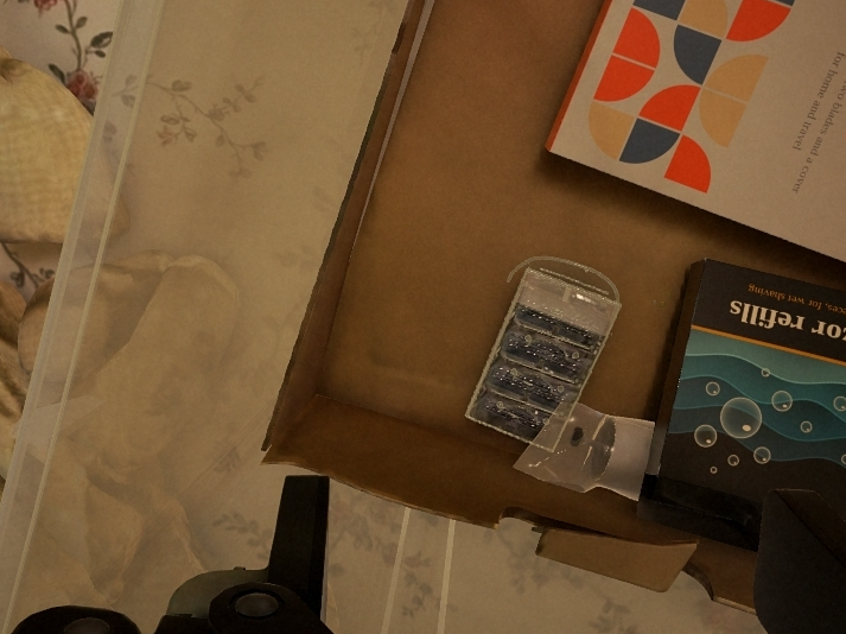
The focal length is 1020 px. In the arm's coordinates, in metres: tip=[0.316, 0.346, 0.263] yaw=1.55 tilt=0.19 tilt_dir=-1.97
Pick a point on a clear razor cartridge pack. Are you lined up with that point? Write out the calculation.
Clear razor cartridge pack: pixel (541, 373)
Where the gripper would land: (539, 276)
Offset right in the picture ≈ 0.004 m
Offset up in the picture ≈ -0.045 m
Picture right, in the arm's axes = (cos(yaw), sin(yaw)) = (cos(1.55), sin(1.55)) = (0.021, 1.000)
Picture up, in the arm's axes = (-sin(yaw), cos(yaw)) = (-1.000, 0.021)
Move = offset right × picture right + offset up × picture up = 0.004 × (0.021, 1.000) + (-0.045) × (-1.000, 0.021) = (0.045, 0.003) m
Goal = tip + move = (0.316, 0.346) + (0.045, 0.003) = (0.361, 0.349) m
Length of the move = √(0.045² + 0.003²) = 0.045 m
Lined up (within 0.02 m)? 0.045 ≥ 0.02, so no
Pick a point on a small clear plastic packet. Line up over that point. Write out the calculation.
Small clear plastic packet: pixel (589, 456)
Where the gripper would land: (539, 276)
Offset right in the picture ≈ 0.027 m
Offset up in the picture ≈ -0.076 m
Picture right, in the arm's axes = (cos(yaw), sin(yaw)) = (cos(1.55), sin(1.55)) = (0.021, 1.000)
Picture up, in the arm's axes = (-sin(yaw), cos(yaw)) = (-1.000, 0.021)
Move = offset right × picture right + offset up × picture up = 0.027 × (0.021, 1.000) + (-0.076) × (-1.000, 0.021) = (0.077, 0.025) m
Goal = tip + move = (0.316, 0.346) + (0.077, 0.025) = (0.393, 0.371) m
Length of the move = √(0.077² + 0.025²) = 0.081 m
Lined up before the move (within 0.02 m)? 0.081 ≥ 0.02, so no
